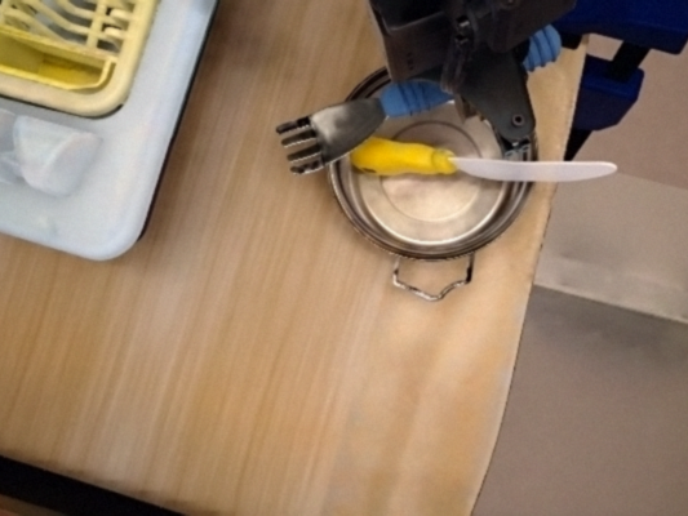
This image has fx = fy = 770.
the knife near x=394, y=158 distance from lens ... 36.8 centimeters.
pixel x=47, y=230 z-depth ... 33.0 centimeters.
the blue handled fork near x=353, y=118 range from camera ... 35.3 centimeters.
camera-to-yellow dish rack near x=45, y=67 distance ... 37.8 centimeters.
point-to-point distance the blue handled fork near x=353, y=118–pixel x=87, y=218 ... 12.5 centimeters.
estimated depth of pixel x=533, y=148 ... 36.4 centimeters.
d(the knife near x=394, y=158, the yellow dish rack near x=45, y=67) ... 17.6 centimeters.
